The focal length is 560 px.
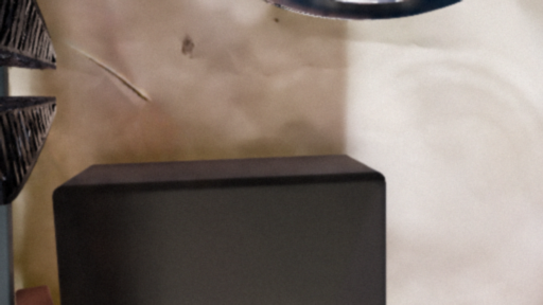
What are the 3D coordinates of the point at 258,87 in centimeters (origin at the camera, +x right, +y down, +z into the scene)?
(-0.5, -2.6, 21.8)

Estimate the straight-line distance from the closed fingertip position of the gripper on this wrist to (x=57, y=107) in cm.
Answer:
1.4

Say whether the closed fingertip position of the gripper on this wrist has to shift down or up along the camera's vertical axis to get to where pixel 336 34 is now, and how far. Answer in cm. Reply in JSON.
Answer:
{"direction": "up", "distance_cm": 2.1}

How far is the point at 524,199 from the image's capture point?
22.9 cm

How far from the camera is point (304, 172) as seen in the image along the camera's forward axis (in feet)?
0.58

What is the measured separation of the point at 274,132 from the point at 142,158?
0.172 feet

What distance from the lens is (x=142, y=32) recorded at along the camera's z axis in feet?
0.68

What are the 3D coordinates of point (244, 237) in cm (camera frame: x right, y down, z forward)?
(-0.8, 2.6, 16.9)

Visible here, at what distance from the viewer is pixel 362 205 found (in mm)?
171

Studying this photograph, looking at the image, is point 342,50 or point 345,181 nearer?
point 345,181

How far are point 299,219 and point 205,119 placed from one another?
6.8 centimetres

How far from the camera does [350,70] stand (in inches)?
8.57

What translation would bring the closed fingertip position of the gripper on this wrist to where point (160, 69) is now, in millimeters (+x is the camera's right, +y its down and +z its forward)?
(38, -7, 15)

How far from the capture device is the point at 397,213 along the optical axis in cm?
23.1

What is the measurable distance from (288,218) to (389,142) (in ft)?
0.24

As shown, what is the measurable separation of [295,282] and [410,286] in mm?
81

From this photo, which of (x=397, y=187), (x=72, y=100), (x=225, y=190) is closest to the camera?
(x=225, y=190)

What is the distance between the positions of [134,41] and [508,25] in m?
0.14

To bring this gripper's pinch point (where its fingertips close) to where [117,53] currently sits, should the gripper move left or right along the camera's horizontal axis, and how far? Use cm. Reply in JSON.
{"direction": "right", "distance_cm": 2.3}

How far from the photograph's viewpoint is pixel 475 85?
226 millimetres

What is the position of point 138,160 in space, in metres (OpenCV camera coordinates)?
(-0.051, 0.003, 0.215)

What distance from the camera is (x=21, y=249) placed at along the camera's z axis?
0.723 feet

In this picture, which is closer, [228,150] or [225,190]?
[225,190]

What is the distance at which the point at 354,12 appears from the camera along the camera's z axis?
17.5cm

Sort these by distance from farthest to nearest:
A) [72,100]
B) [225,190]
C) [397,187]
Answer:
[397,187], [72,100], [225,190]

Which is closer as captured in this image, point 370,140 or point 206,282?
point 206,282

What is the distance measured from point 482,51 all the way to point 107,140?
150 mm
